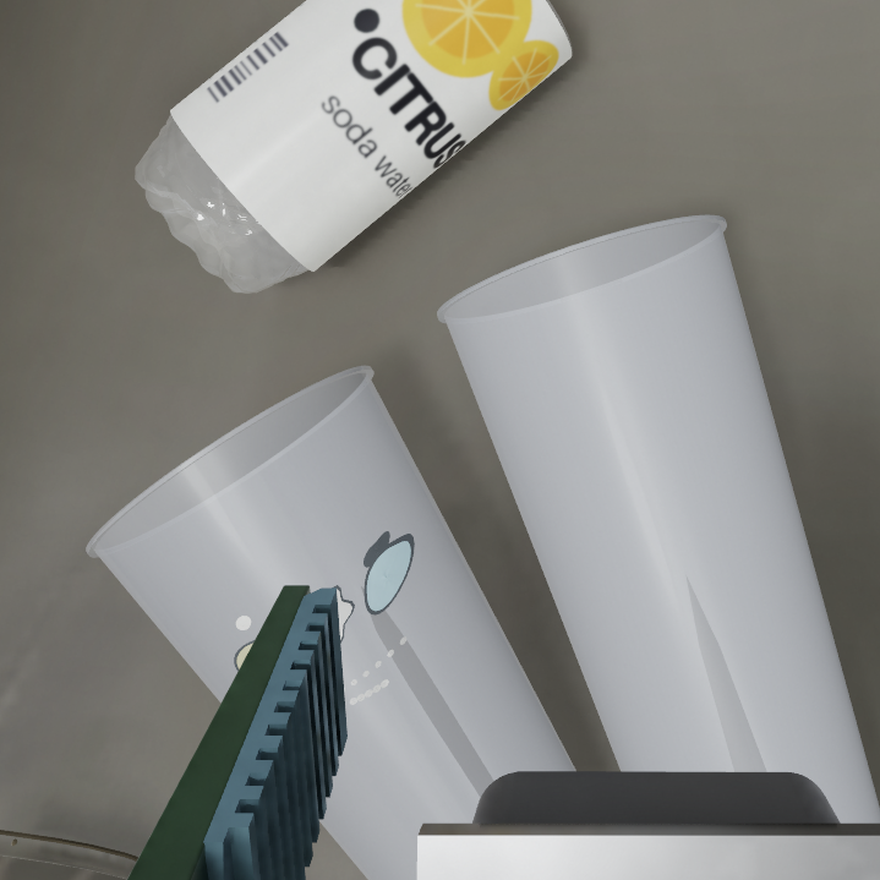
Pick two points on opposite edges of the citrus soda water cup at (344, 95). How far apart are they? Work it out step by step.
True span ≈ 5.8 cm
Edge pixels: (283, 19), (417, 185)
Span in pixels = √((417 - 283)² + (185 - 19)²) = 213 px
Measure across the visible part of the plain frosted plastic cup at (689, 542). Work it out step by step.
True span ≈ 6.5 cm
Edge pixels: (547, 580), (800, 514)
Span in pixels = √((800 - 547)² + (580 - 514)²) = 261 px
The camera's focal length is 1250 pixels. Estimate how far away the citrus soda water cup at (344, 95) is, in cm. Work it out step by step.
Depth = focal length · true span / span in pixels = 1250 · 5.8 / 213 = 34.0 cm
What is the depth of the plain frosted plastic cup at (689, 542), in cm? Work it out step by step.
Depth = focal length · true span / span in pixels = 1250 · 6.5 / 261 = 31.1 cm
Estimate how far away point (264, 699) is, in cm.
14.6
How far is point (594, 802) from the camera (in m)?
0.078
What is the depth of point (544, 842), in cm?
6.8
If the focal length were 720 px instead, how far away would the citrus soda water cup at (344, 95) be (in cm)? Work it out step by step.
Depth = focal length · true span / span in pixels = 720 · 5.8 / 213 = 19.6 cm
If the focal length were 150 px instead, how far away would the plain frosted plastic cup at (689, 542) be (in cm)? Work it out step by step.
Depth = focal length · true span / span in pixels = 150 · 6.5 / 261 = 3.7 cm
